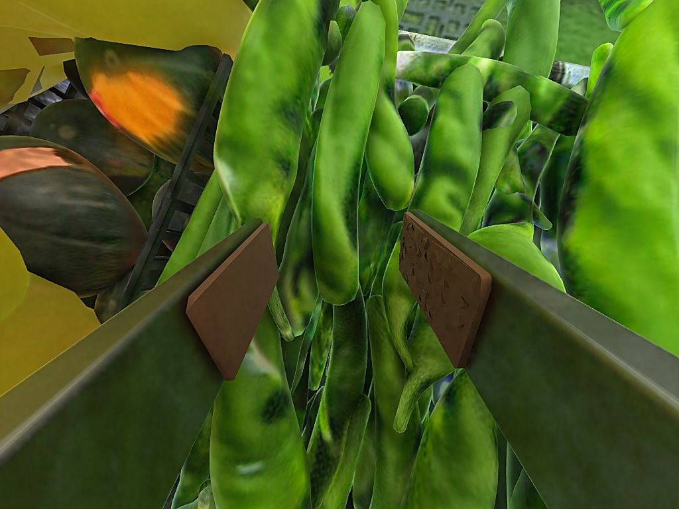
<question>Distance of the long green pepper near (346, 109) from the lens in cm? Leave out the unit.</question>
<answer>9.6</answer>
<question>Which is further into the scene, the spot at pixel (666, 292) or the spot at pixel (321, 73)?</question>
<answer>spot at pixel (321, 73)</answer>
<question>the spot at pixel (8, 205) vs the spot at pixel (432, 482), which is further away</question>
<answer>spot at pixel (8, 205)</answer>
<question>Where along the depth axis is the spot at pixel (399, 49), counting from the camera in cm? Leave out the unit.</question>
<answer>16.5</answer>
